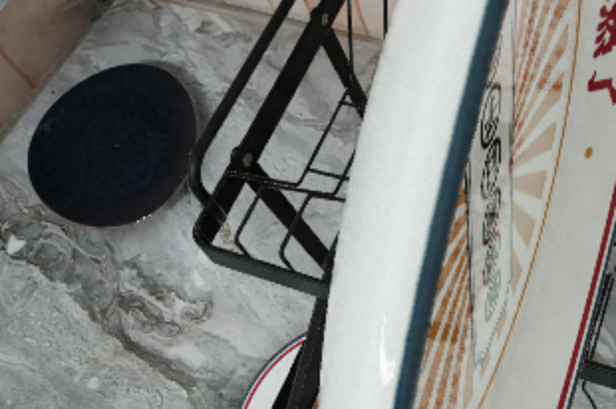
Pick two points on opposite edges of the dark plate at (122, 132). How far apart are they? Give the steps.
Real span ≈ 16.8 cm
Edge pixels: (51, 212), (180, 83)
Span in pixels = √((180 - 51)² + (212 - 83)²) = 182 px
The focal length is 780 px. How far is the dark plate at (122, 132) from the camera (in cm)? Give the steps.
Depth = focal length · real span / span in pixels = 780 · 16.8 / 182 = 72.0 cm
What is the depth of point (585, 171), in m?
0.227
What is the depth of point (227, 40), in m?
0.789
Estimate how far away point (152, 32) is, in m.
0.823
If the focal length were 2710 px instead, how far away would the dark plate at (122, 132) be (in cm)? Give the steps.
Depth = focal length · real span / span in pixels = 2710 · 16.8 / 182 = 250.2 cm
